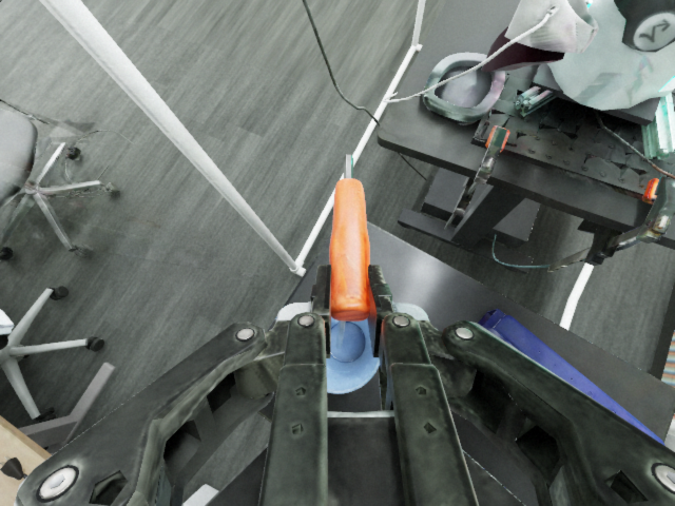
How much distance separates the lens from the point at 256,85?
1.804 meters

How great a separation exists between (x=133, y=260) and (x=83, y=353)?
47.4 centimetres

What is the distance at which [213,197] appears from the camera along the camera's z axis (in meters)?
1.626

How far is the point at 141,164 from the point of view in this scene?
1719 millimetres

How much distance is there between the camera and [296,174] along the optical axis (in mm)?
1623

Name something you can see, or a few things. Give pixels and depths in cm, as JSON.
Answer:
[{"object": "chair", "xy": [20, 158], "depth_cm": 118.2}]

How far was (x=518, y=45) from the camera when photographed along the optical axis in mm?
415

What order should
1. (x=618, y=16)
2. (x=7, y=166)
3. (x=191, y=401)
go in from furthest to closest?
1. (x=7, y=166)
2. (x=618, y=16)
3. (x=191, y=401)

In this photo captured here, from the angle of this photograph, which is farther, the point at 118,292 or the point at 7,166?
the point at 118,292

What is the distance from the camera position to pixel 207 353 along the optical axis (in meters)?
0.088

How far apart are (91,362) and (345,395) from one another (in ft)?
5.158

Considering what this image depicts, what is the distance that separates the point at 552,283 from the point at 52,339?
7.662 ft

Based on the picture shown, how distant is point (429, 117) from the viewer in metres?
0.522

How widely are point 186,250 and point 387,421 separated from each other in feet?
5.490

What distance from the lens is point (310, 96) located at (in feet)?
5.749

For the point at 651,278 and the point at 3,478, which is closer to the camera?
the point at 3,478

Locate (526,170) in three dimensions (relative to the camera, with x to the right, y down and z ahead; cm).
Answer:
(29.3, -12.8, 48.0)

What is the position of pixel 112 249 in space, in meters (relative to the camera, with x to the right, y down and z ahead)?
(-1.155, -0.019, 1.592)
